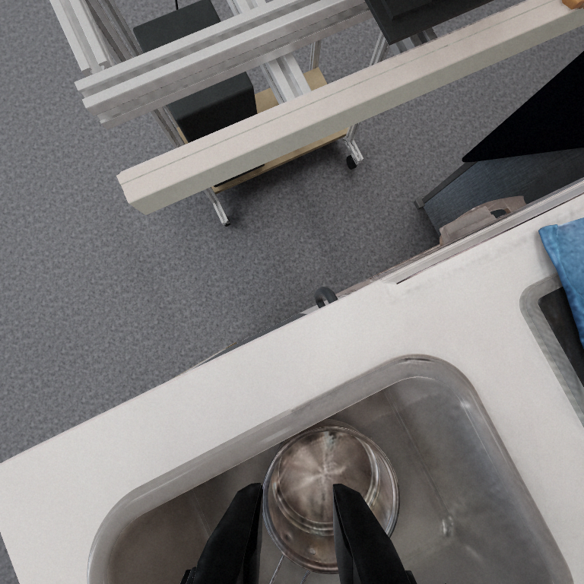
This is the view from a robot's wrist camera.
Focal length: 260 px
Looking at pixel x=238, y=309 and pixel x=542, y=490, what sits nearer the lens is pixel x=542, y=490.
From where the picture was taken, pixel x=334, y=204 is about 82.5 cm away.
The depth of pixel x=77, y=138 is 82.6 cm.
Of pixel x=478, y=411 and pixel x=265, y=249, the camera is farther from pixel x=265, y=249.
